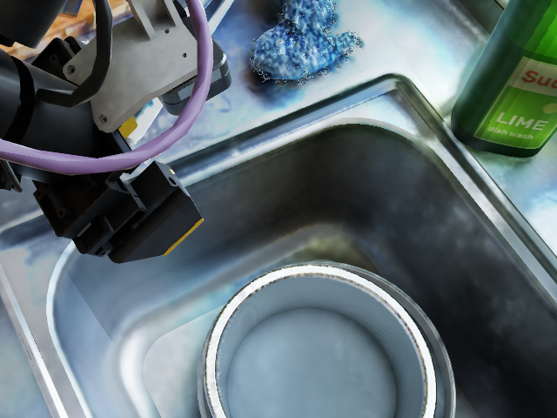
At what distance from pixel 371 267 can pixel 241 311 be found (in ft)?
0.590

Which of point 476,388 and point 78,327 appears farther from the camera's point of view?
point 476,388

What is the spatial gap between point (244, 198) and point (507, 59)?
245mm

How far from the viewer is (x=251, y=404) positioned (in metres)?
0.578

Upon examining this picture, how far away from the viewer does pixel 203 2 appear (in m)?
0.609

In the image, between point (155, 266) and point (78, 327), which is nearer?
point (78, 327)

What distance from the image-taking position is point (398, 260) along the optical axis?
667 millimetres

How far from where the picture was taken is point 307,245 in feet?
2.306

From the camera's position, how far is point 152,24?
362 mm

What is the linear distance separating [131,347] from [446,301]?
30.0 cm

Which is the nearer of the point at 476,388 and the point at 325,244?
the point at 476,388

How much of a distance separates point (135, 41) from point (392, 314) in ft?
1.137

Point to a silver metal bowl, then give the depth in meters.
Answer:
[357, 296], 0.606 meters

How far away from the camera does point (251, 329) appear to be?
23.98 inches

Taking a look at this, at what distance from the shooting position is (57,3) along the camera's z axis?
0.953 ft

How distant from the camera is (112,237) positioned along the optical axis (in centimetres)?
38.4

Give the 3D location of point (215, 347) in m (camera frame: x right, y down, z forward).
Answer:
(-0.052, 0.113, 0.542)

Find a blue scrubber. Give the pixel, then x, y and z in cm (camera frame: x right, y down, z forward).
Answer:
[302, 31], at (2.1, -15.6, 58.5)

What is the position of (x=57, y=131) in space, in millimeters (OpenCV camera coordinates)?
(-111, -39, 333)
